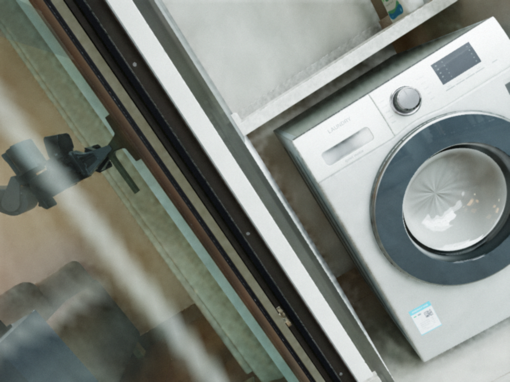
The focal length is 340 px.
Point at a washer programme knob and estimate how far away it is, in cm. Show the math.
Location: (411, 99)
Edge pixels: (397, 90), (416, 108)
Apparent span = √((416 - 397)² + (108 - 90)²) = 26 px
Physical span ≈ 6.5 cm
Depth = focal length · physical span / apparent span = 340 · 6.5 / 26 = 85.0 cm
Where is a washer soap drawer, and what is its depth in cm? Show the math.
Location: (331, 150)
Edge pixels: (303, 162), (381, 115)
Apparent span = √((381 - 303)² + (162 - 115)²) = 91 px
Physical span ≈ 23.3 cm
Depth = focal length · physical span / apparent span = 340 · 23.3 / 91 = 87.1 cm
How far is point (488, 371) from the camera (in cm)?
97.6
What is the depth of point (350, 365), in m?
1.06
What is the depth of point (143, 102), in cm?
84.8
